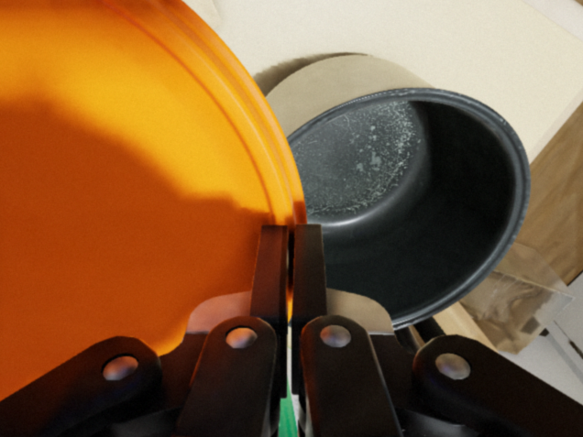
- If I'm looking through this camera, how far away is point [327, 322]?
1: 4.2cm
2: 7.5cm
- 2
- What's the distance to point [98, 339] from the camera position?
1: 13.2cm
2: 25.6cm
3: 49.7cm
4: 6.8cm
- 1
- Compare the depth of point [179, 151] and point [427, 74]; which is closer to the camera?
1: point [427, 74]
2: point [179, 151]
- 2
